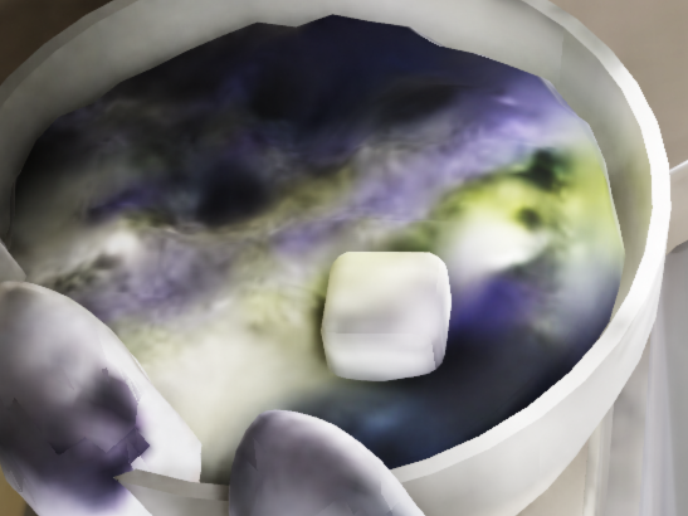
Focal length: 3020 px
<question>Give me the range from the camera to the spot at (39, 449). Report lengths in mm.</question>
<answer>478 mm</answer>
<question>how about the spot at (486, 486), is it farther than 270 mm from the camera
(Y/N)</question>
<answer>Y</answer>
<question>Tell me the distance from the viewpoint to the spot at (89, 227). Report lengths in mm.</question>
<answer>527 mm</answer>
<question>Checking: how far is the spot at (321, 483) from my camera right now (mm)?</question>
<answer>449 mm</answer>
<question>camera to the spot at (138, 431) distance pls
Report lengths in mm.</question>
<answer>481 mm</answer>
